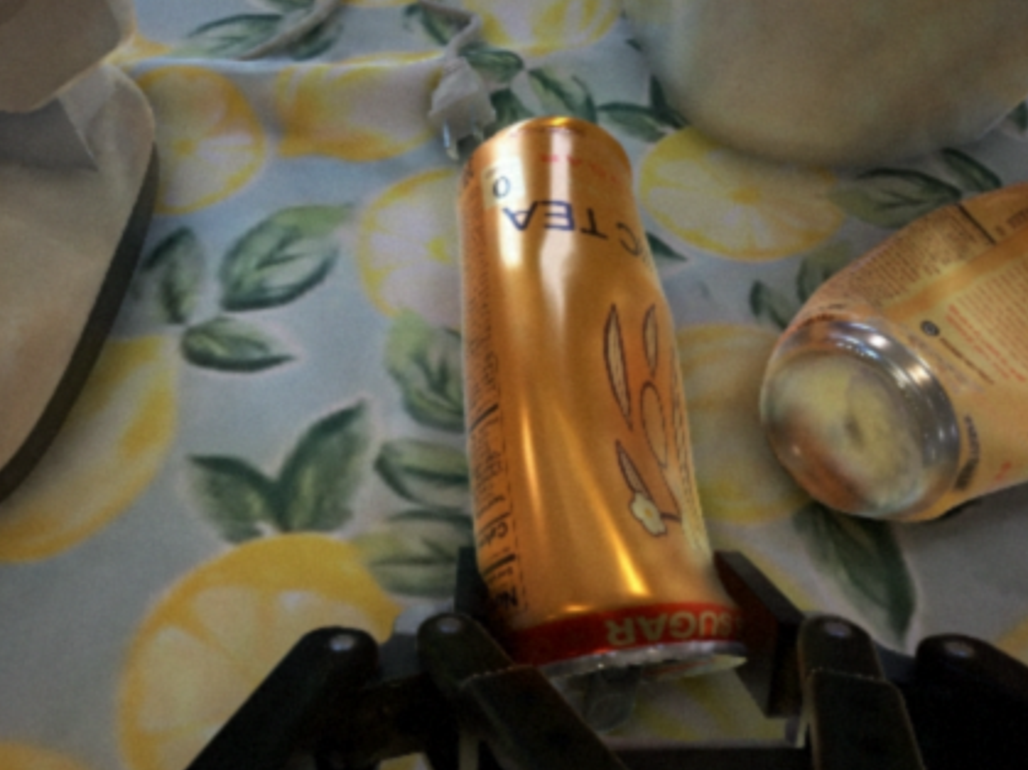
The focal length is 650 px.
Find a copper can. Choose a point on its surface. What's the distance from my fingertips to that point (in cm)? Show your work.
Where the fingertips would meet: at (597, 577), depth ≈ 16.9 cm
Copper can: at (631, 552), depth ≈ 12.5 cm
Ahead = object depth − fingertip depth = 12.5 − 16.9 = -4.4 cm
Right of the fingertips ≈ 0.0 cm
Down from the fingertips ≈ -1.3 cm
Total distance = √(ahead² + right² + down²) = √((-4.4)² + 0.0² + (-1.3)²) = 4.6 cm
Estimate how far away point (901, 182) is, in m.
0.258
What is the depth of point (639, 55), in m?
0.290
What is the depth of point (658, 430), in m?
0.159
